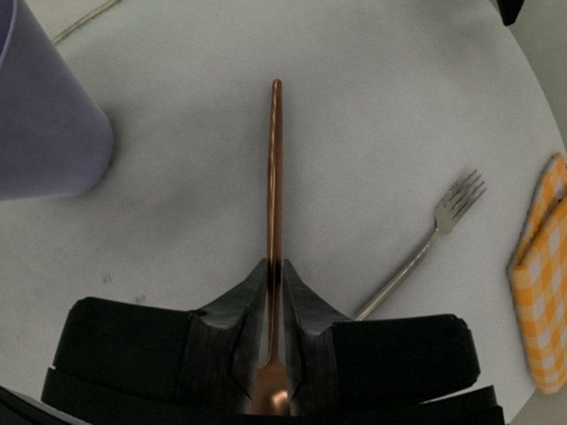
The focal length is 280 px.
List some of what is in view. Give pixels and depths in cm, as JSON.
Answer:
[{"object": "silver utensil", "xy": [441, 218], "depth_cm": 20.4}]

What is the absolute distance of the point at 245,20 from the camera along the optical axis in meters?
0.176

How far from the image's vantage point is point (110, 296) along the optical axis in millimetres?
158

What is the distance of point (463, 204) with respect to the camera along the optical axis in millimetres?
208

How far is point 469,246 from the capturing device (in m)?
0.215

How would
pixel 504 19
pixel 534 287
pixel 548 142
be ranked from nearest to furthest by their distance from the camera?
pixel 504 19 → pixel 534 287 → pixel 548 142

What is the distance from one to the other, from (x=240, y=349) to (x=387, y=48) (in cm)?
24.0

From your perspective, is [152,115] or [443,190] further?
[443,190]

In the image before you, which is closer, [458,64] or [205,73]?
[205,73]

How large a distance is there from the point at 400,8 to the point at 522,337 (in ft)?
1.321

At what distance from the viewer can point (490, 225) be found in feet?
0.728

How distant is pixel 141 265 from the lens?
0.163m

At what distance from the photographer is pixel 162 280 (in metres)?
0.165

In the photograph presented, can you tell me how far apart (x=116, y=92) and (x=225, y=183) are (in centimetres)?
10.2

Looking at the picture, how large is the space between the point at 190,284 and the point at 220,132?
99 millimetres

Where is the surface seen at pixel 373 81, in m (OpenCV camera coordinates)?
(0.070, -0.101, 0.196)

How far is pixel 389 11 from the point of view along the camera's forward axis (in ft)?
0.662

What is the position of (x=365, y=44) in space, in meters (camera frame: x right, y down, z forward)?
(0.066, -0.136, 0.195)
